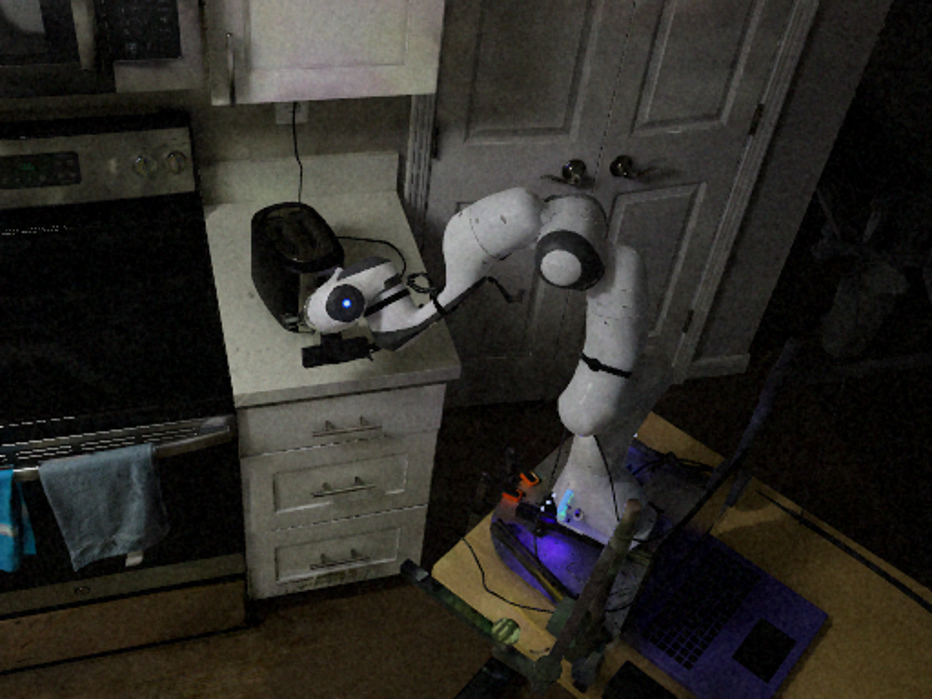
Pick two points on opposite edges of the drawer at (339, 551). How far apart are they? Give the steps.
Real size ≈ 44.8 cm
Opposite edges: (247, 567), (423, 537)
Size in pixels = √((423 − 247)² + (567 − 537)²) = 179 px
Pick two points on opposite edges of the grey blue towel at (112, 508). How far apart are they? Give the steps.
Real size ≈ 21.6 cm
Opposite edges: (56, 518), (162, 500)
Size in pixels = √((162 − 56)² + (518 − 500)²) = 108 px
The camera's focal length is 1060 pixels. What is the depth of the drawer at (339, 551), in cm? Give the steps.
Distance = focal length × real size ÷ size in pixels = 1060 × 44.8 ÷ 179 = 265.3 cm
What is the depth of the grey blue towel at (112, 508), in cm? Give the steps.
Distance = focal length × real size ÷ size in pixels = 1060 × 21.6 ÷ 108 = 212.0 cm
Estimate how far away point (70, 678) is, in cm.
263.6
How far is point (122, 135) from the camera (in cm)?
229.0
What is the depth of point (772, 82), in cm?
280.9
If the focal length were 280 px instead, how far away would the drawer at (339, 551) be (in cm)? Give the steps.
Distance = focal length × real size ÷ size in pixels = 280 × 44.8 ÷ 179 = 70.1 cm
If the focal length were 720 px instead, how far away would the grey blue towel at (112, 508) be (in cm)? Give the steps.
Distance = focal length × real size ÷ size in pixels = 720 × 21.6 ÷ 108 = 144.0 cm
